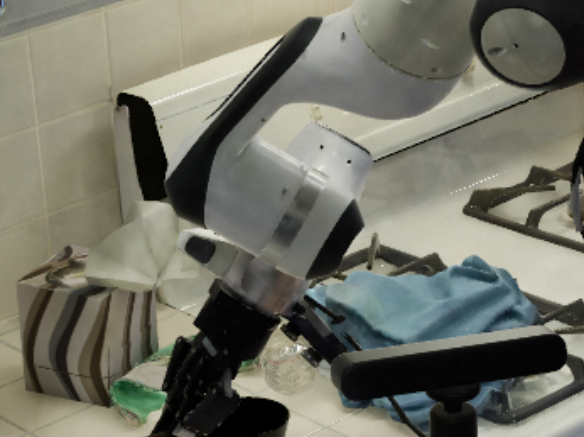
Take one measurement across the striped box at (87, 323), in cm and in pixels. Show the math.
Real span ≈ 18.3 cm
Edges: (82, 246), (94, 404)
Apparent span = √((94 − 82)² + (404 − 246)²) = 158 px
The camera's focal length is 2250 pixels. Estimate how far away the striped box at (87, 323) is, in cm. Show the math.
Distance from the camera = focal length × real span ÷ apparent span = 2250 × 18.3 ÷ 158 = 260.6 cm
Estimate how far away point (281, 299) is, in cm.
213.3
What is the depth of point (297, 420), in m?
2.385
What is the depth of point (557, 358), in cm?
167.2
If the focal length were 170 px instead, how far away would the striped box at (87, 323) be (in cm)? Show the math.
Distance from the camera = focal length × real span ÷ apparent span = 170 × 18.3 ÷ 158 = 19.7 cm
